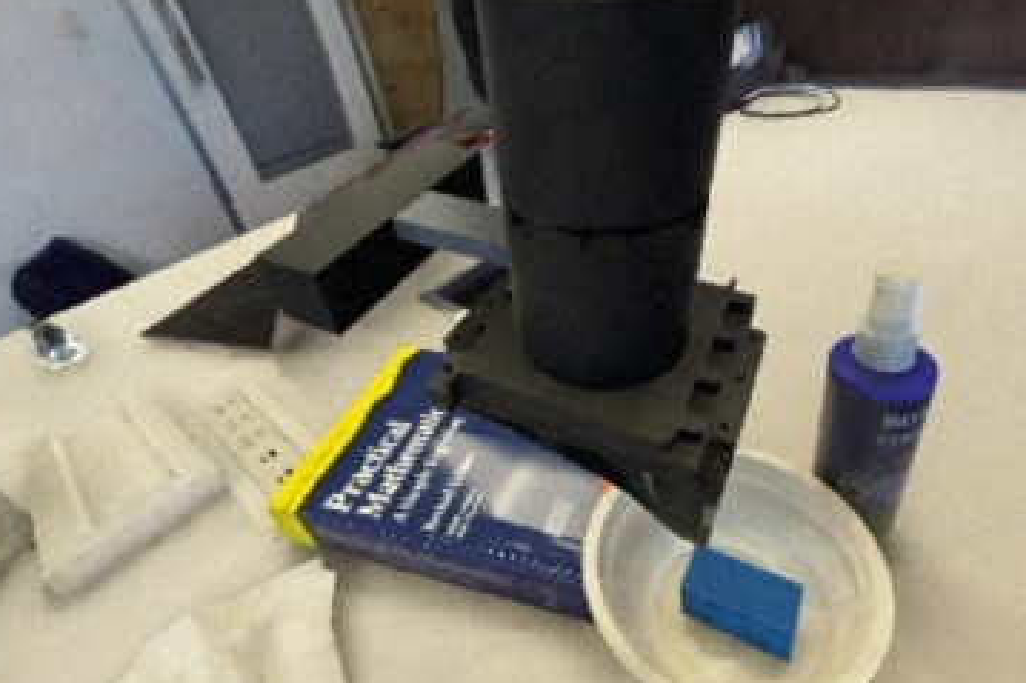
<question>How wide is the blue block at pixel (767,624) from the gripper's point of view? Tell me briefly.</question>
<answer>roughly 4.0 centimeters</answer>
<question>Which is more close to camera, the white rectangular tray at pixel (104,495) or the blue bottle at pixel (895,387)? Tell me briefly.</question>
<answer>The blue bottle, by the look of it.</answer>
